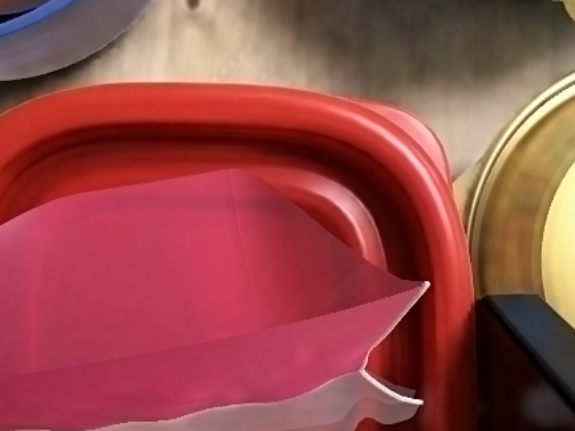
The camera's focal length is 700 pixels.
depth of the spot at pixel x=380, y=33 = 18 cm
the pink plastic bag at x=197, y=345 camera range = 6 cm
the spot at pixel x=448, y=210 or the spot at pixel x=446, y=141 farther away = The spot at pixel x=446, y=141
